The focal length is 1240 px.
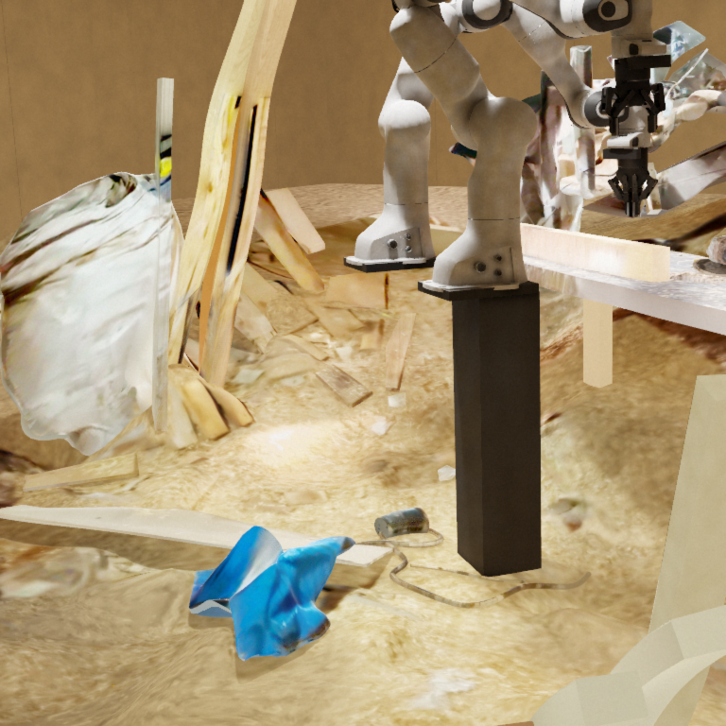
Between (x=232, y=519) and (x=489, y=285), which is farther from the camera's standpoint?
(x=232, y=519)

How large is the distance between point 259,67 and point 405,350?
1085 mm

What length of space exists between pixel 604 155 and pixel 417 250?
52.9cm

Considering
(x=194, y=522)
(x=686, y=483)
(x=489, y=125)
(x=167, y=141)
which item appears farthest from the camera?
(x=167, y=141)

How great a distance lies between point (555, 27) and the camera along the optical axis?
267.9cm

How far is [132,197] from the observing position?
3.173m

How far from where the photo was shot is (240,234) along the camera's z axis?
128.91 inches

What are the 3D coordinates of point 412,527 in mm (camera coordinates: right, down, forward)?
(116, 383, 2895)

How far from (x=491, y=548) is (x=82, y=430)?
1213mm

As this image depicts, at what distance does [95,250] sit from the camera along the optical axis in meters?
3.191

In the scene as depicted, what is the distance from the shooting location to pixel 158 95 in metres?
3.229

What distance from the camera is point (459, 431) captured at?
2724mm

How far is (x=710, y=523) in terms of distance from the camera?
1.418 metres

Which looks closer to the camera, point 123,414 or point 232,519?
point 232,519

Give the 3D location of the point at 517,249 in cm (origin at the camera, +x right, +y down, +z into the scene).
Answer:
(32.2, -23.7, 258.1)

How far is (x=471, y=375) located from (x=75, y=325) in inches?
46.05

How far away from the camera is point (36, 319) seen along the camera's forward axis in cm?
321.4
